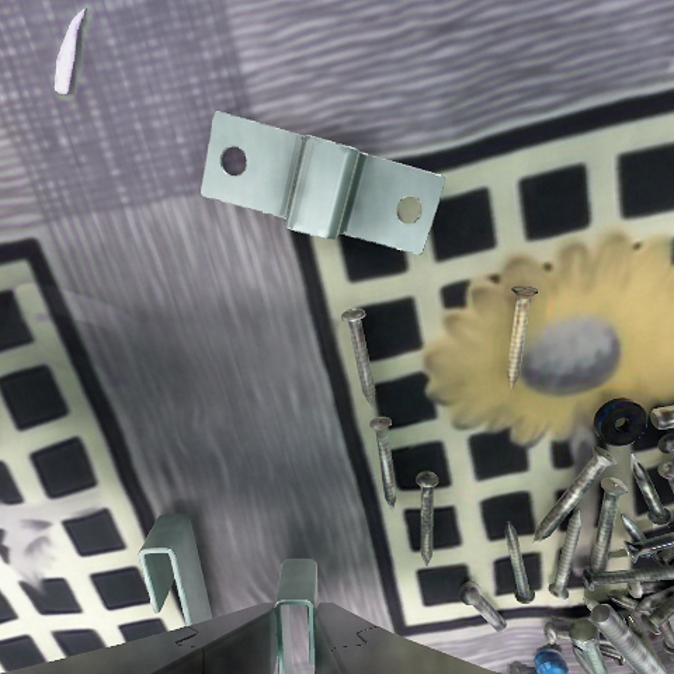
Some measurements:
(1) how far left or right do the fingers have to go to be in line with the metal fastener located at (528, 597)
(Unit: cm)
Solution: 6.0 right
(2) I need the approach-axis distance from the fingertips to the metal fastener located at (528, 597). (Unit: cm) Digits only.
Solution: 1.0
